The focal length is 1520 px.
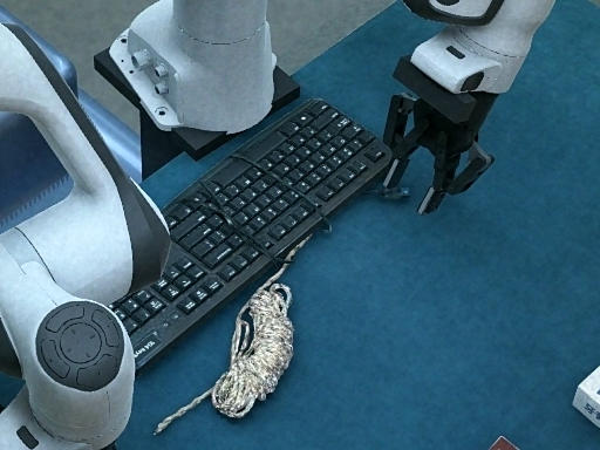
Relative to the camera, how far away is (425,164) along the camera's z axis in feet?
6.146

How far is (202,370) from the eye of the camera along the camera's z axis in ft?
5.479

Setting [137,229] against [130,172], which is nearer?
[137,229]

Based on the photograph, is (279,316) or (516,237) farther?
(516,237)

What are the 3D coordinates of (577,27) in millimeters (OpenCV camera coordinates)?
(372, -265, 2039)

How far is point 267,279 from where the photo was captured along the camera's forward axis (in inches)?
68.96

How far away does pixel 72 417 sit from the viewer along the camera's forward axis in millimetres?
1214

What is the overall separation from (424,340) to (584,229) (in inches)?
10.32

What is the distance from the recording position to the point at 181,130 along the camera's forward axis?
1.855 metres

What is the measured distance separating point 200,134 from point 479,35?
0.423 metres

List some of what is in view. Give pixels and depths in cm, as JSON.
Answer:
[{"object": "beige rope hank", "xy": [267, 315], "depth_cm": 168.7}]

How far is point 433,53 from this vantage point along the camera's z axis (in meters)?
1.571

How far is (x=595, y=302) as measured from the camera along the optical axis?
1759 millimetres

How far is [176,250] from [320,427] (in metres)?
0.273

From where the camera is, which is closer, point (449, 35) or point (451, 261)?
point (449, 35)

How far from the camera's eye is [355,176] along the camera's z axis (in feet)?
5.977

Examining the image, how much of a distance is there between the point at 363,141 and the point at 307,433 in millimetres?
404

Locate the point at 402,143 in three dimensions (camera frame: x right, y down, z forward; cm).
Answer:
(11.4, -9.1, 169.6)
